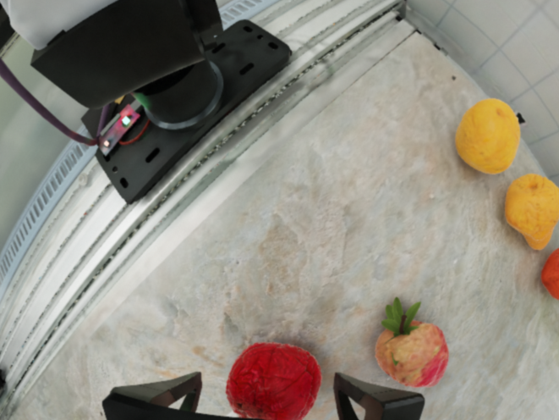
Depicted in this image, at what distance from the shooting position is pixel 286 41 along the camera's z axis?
231mm

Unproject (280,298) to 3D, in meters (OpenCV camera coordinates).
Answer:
(0.001, 0.070, 0.203)

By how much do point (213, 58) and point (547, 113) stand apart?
40.7 centimetres

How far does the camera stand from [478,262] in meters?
0.202

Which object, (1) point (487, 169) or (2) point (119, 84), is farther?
(1) point (487, 169)

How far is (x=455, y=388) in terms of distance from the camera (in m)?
0.188

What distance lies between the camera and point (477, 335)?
19.4cm

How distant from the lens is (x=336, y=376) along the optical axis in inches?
5.83

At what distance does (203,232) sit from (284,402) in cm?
14.1

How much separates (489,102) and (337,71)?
0.487ft

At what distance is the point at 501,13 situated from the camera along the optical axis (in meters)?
0.162

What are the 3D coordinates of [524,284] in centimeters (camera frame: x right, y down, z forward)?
(27.3, 8.7, 19.8)

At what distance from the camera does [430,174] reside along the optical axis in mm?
212

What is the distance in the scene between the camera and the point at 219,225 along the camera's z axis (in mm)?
210

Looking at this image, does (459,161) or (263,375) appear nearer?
(263,375)

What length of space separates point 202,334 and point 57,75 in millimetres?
206

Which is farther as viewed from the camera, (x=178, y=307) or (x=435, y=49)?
(x=435, y=49)

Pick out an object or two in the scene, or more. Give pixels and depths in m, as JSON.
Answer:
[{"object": "dark red fruit", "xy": [270, 391], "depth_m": 0.135}, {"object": "orange fruit", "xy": [487, 146], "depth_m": 0.164}]
